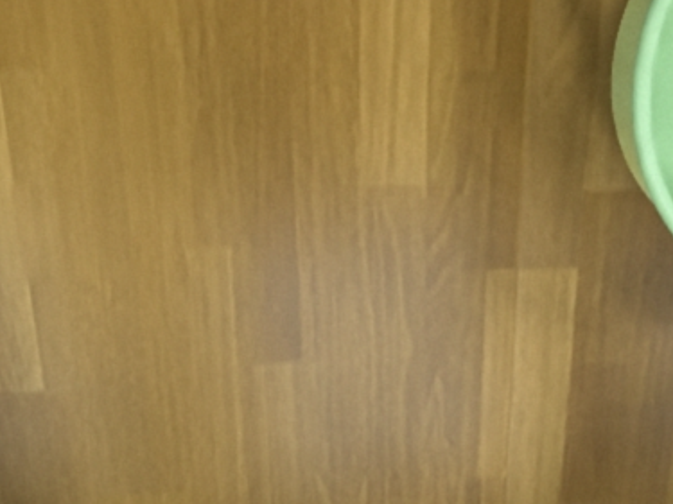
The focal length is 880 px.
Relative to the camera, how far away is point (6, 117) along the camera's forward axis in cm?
34.7

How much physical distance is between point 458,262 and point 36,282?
173 millimetres

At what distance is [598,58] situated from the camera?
0.35 m

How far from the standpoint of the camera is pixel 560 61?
1.156 feet

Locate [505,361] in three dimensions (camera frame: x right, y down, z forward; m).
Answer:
(0.076, 0.049, 0.385)

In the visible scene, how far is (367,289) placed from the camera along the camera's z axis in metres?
0.37

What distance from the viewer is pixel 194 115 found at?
13.80 inches

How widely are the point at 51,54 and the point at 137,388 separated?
0.451 ft

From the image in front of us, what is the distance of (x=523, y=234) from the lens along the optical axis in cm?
37.0

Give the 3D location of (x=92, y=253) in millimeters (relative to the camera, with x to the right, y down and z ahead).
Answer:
(-97, 1, 363)

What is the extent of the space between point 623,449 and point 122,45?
28.0 cm

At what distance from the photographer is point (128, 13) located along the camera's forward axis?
13.37 inches

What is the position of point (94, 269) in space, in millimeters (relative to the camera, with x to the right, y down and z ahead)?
(-97, 8, 364)

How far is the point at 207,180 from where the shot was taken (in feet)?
1.17

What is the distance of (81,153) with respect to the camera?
35.2 centimetres
